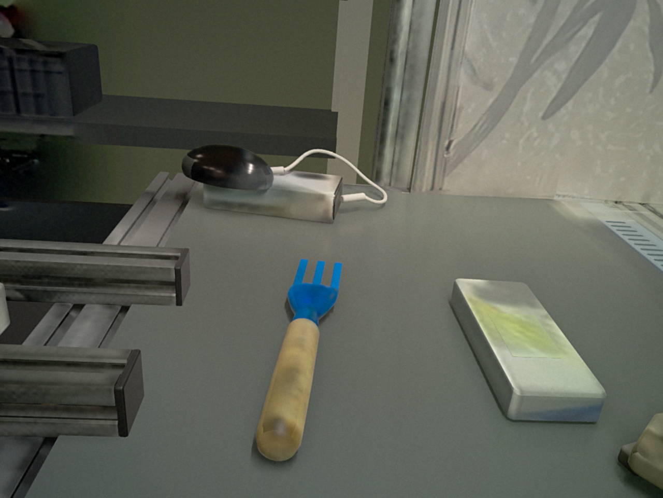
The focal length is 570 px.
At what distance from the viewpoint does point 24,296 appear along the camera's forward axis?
1.169 feet

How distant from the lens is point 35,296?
14.04 inches

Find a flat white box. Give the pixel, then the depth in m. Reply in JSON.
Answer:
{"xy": [508, 318], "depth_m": 0.343}

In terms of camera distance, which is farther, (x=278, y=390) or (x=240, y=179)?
(x=240, y=179)

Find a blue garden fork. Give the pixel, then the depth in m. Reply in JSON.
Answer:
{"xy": [290, 417], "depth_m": 0.249}

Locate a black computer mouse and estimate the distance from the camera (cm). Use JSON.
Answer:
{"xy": [215, 158], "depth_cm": 49.1}

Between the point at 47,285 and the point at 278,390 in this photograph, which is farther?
the point at 47,285

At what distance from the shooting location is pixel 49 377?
9.80 inches

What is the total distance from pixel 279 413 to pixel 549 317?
186mm

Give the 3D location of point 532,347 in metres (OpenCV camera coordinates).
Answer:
(0.111, 0.054, 0.316)

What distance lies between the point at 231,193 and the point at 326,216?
0.088 meters

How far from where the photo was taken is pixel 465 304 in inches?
14.10

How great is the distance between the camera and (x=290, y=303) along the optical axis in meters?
0.357

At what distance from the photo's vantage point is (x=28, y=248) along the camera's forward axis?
36.3cm

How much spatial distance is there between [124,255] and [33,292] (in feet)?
0.190

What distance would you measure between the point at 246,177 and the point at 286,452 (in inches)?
11.40

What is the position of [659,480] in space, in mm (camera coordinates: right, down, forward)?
(138, 97, 240)

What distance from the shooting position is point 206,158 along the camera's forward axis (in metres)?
0.494

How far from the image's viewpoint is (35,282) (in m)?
0.361

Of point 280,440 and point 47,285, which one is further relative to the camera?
point 47,285
